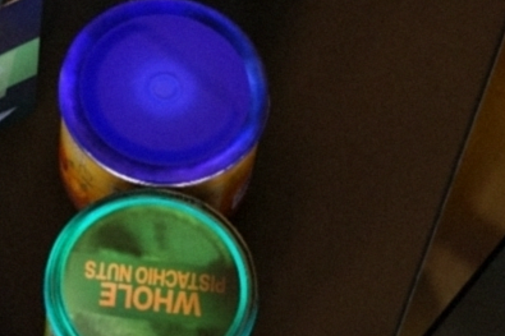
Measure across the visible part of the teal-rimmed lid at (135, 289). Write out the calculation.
Physical size: about 8.7 cm
Edge pixels: (45, 289), (257, 289)
Size in pixels = 257 - 45 = 212 px
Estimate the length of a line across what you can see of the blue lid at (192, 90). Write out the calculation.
Physical size: about 8.8 cm
Edge pixels: (58, 90), (269, 90)
Size in pixels = 269 - 58 = 211 px
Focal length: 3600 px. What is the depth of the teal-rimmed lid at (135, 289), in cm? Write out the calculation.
Depth = focal length * physical size / size in pixels = 3600 * 8.7 / 212 = 147.7 cm
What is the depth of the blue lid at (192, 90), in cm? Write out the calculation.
Depth = focal length * physical size / size in pixels = 3600 * 8.8 / 211 = 150.1 cm
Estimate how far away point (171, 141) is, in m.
1.49
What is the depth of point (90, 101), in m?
1.50
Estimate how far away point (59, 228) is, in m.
1.54
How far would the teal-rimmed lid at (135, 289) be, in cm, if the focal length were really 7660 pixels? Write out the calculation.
Depth = focal length * physical size / size in pixels = 7660 * 8.7 / 212 = 314.3 cm
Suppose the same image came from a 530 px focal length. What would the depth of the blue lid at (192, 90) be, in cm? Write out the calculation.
Depth = focal length * physical size / size in pixels = 530 * 8.8 / 211 = 22.1 cm
